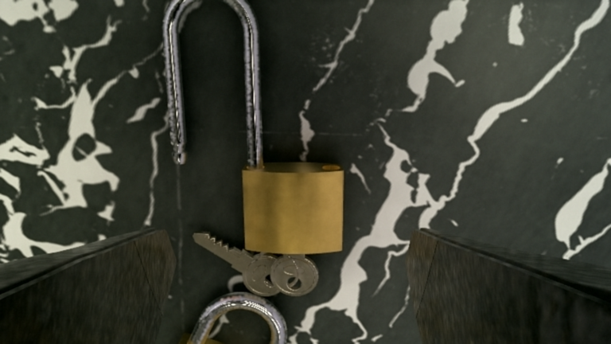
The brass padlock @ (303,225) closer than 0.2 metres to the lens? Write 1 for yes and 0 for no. 1
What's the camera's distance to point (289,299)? 0.172 metres
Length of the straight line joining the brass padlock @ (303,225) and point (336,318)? 0.047 metres
